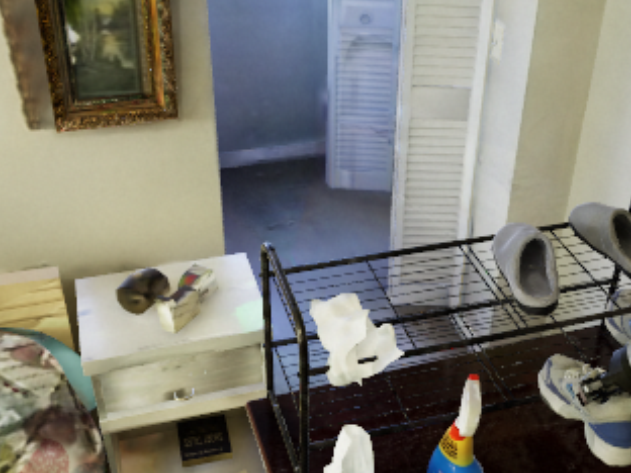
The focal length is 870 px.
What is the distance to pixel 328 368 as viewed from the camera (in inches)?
55.66

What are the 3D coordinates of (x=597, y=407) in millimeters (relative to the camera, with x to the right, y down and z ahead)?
(435, 264, 1314)

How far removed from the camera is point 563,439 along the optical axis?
67.13 inches

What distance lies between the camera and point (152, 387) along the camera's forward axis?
7.179 feet

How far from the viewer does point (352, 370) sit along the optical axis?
1.412 m

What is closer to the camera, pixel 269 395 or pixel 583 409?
pixel 583 409

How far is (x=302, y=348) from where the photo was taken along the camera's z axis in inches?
54.21

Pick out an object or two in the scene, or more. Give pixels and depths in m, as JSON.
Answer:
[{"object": "grey slide", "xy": [530, 279], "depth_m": 1.570}]

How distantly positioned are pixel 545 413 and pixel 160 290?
3.312 ft

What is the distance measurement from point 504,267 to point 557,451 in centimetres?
39.6

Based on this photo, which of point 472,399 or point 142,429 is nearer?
point 472,399

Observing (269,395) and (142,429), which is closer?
(269,395)

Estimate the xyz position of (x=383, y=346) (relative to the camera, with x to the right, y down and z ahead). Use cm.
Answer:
(11.3, 18.4, 144.0)

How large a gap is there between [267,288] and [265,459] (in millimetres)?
334

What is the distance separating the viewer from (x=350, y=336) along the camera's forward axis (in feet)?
4.758

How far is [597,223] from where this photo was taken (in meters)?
1.670

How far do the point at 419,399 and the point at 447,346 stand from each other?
0.379 metres

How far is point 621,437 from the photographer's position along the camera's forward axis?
1.285m
